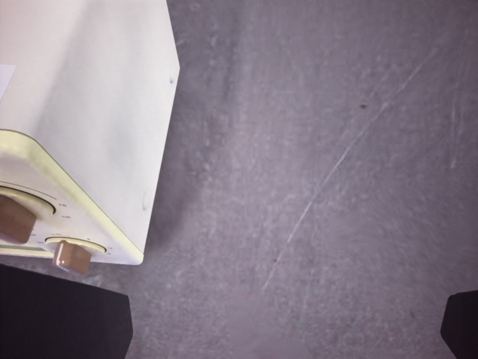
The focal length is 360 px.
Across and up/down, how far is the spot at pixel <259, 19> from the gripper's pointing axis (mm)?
Shift 14 mm right and 92 mm up.
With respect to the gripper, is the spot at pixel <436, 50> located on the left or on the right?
Looks like right.
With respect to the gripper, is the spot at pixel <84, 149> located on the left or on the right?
Looks like left.
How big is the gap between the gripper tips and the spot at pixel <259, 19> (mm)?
Looks like 420 mm.
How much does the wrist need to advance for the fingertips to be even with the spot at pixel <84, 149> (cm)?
The spot at pixel <84, 149>: 9.4 cm.
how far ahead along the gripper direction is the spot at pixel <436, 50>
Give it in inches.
Roughly 14.7 in.
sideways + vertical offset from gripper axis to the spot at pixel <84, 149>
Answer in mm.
Go 84 mm left and 14 mm up.
